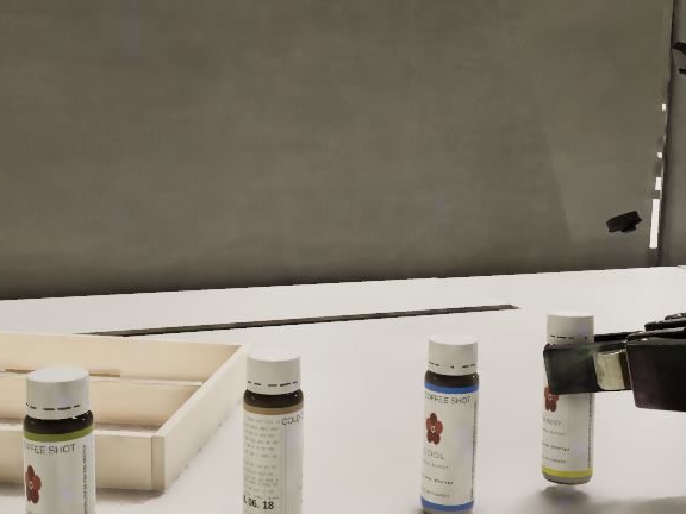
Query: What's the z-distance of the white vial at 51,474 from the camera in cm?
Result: roughly 32.1 cm
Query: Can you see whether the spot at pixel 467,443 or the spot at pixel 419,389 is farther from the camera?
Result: the spot at pixel 419,389
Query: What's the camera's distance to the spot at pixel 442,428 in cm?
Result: roughly 38.3 cm
